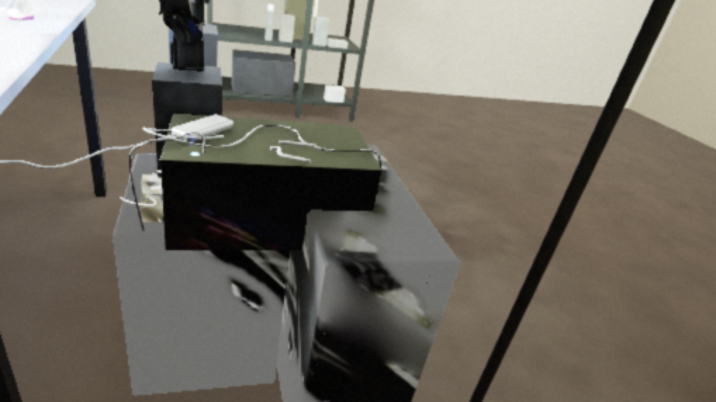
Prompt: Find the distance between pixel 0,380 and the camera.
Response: 89.8 cm

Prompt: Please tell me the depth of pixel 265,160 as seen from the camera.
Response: 84.4 cm

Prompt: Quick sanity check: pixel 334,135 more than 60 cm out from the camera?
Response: Yes

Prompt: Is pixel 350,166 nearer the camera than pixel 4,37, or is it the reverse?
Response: Pixel 350,166

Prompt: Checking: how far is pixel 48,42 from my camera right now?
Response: 103.9 cm

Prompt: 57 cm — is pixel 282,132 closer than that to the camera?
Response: No

